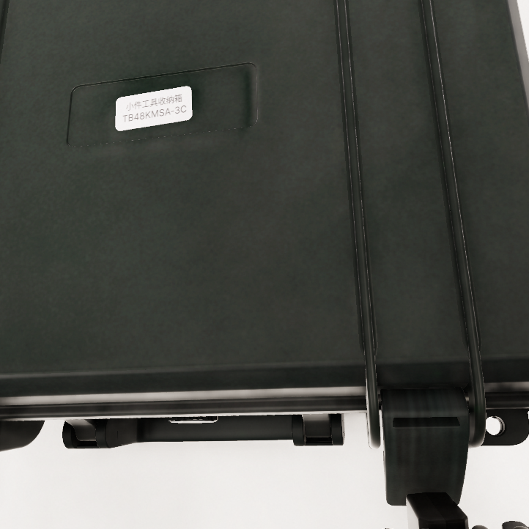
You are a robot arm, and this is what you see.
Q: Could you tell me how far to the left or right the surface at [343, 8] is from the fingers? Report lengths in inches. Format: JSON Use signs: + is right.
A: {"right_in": -0.9}
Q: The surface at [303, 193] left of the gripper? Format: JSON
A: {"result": true}
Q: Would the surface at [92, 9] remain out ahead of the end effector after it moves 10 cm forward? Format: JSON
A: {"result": false}
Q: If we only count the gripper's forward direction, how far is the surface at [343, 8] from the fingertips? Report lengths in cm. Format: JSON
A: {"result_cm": 2.2}
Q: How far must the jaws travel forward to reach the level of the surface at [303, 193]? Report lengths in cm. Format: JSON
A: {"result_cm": 0.6}
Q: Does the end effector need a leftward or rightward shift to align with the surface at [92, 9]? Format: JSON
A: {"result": "left"}
